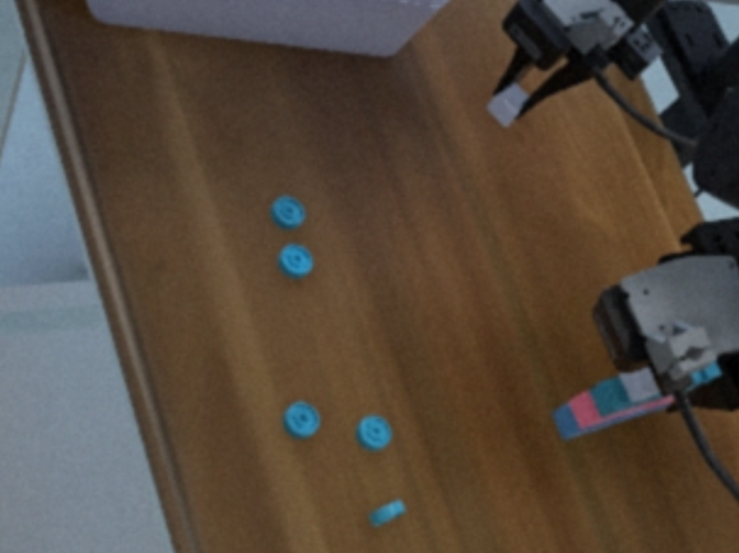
* **point (x=737, y=103) depth (from camera) (centimetres):** 45.3
* **estimated depth of point (x=376, y=8) (centimetres):** 69.1
* **point (x=376, y=8) to point (x=354, y=47) straight line (centimetres):** 4.8
* **point (x=681, y=127) z-depth (centimetres):** 93.4
